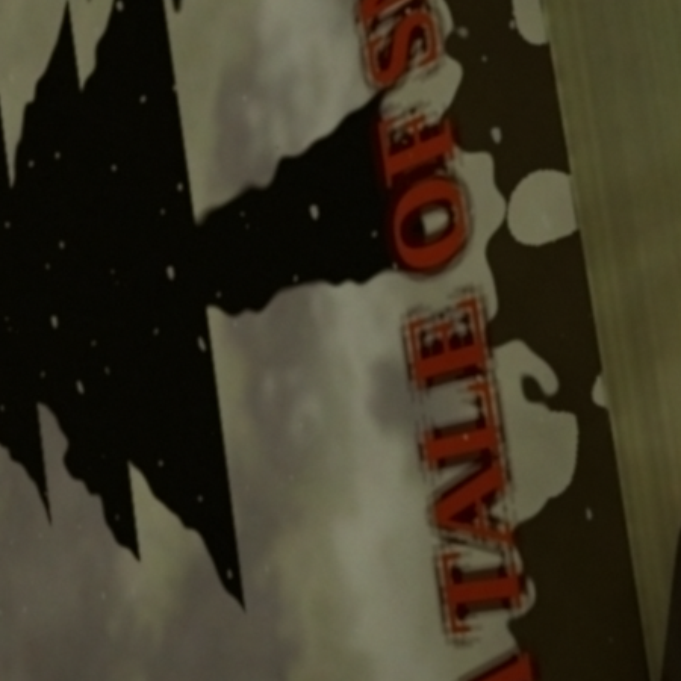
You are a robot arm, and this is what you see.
For the surface at (539, 341) versus the book @ (77, 235), closer to the camera is the surface at (539, 341).
A straight line from the book @ (77, 235) to the surface at (539, 341) would be 6.6 cm long.
Of the surface at (43, 383) and the surface at (409, 630), nearest the camera position is the surface at (409, 630).
The estimated depth of the surface at (26, 395) from the camera is 19.2 cm.
The camera sees the surface at (218, 542) at a depth of 16.5 cm.
The surface at (600, 630) is at a depth of 12.9 cm.
The camera's distance to the surface at (556, 363) comes out to 13.3 cm.
In the real scene, the surface at (43, 383) and the surface at (409, 630) are separated by 6.2 cm, point to point.
